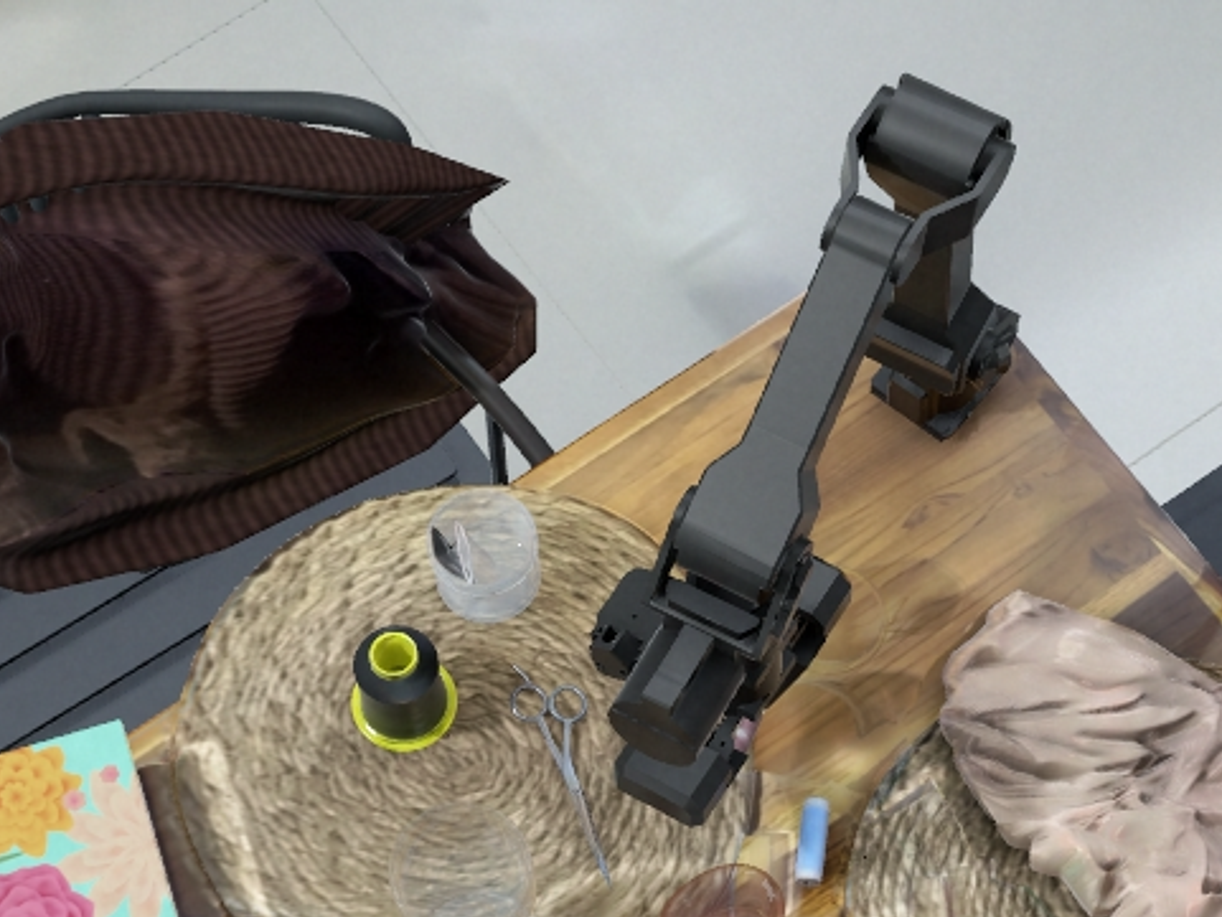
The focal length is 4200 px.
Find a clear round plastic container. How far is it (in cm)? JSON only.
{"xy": [501, 600], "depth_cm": 263.2}
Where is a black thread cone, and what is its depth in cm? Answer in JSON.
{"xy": [423, 712], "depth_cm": 259.1}
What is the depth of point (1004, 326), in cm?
263.4
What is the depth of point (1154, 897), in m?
2.54
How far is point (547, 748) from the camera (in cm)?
262.5
